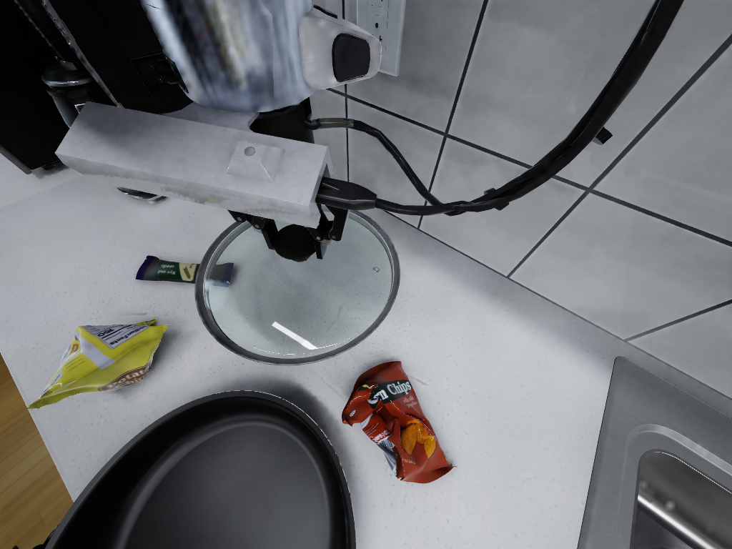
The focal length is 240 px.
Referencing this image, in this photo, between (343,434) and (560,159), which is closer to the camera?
(560,159)

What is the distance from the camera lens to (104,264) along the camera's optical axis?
460 mm

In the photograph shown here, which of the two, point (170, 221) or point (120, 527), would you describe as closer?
point (120, 527)

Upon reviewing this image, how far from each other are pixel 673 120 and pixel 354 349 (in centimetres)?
43.8

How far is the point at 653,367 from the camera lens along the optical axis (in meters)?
0.390

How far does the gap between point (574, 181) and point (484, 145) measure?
12.3 centimetres

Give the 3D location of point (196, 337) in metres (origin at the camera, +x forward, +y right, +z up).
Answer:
(0.390, -0.270, -0.100)

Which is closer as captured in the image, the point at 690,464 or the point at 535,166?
the point at 535,166

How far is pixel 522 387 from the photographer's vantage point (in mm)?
366

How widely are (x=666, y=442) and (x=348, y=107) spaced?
0.707m

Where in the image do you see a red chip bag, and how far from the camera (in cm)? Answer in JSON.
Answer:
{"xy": [398, 437], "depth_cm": 27.1}

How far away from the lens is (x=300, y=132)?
17.6cm

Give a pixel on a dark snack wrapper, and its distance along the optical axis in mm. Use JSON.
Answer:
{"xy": [150, 272], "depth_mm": 438}

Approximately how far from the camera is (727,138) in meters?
0.222

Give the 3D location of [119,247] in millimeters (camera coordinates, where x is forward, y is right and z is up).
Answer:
(483, -488, 53)

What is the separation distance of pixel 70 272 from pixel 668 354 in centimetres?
102.0

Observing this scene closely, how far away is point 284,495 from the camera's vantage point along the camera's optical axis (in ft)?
0.941

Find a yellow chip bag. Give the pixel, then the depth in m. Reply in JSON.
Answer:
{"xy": [88, 367], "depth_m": 0.284}

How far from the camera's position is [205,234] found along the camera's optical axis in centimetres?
51.0

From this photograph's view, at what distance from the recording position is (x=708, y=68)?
206mm
